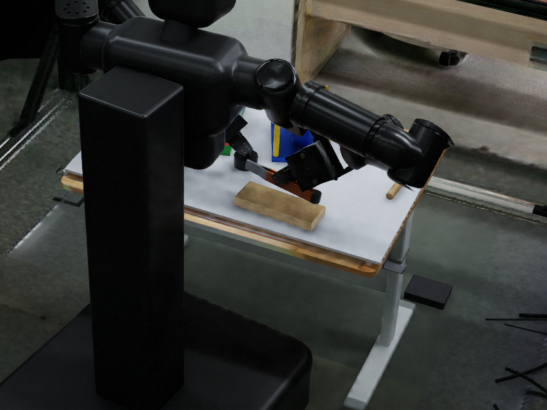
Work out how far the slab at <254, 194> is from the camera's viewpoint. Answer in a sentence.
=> It's 2.85 metres away.
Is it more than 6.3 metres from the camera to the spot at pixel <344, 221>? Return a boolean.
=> False
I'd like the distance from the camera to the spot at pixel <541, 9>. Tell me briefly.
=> Roughly 3.54 metres from the viewpoint.
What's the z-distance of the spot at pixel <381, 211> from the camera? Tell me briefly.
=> 2.86 metres from the camera.
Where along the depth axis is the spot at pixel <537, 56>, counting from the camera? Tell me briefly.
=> About 4.00 metres from the camera.
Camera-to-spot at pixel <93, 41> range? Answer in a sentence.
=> The spot at pixel <93, 41> sits about 2.50 metres away.
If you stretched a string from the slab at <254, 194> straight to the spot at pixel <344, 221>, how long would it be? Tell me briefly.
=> Just about 0.22 metres.
